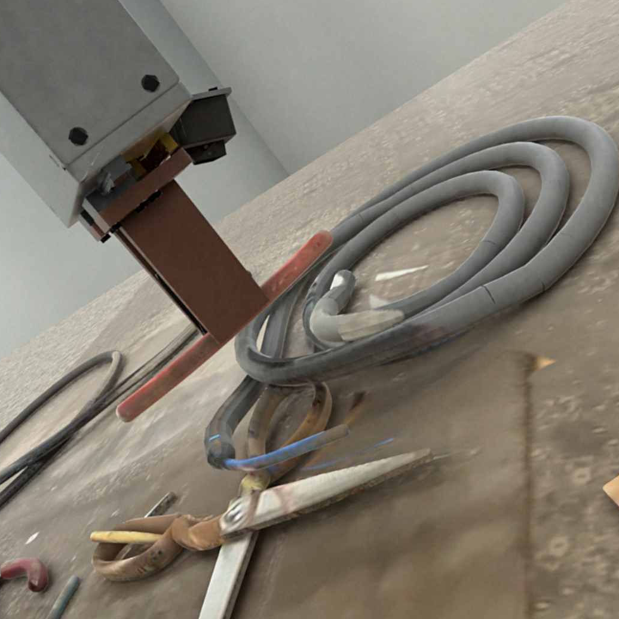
what is distance of the scissors @ (261, 505) to the camera
(in centimeters) Roughly is fine. About 29 cm
Compute the depth of point (308, 474) in camera coordinates. (in centimeters) Roughly is fine. About 30 cm
Estimate how far from the lens point (125, 474) is. (in centimeters) Roughly is fine. About 44 cm
Report the depth value at the pale yellow stick @ (142, 536). (in centimeters) Roughly is fine. About 33 cm
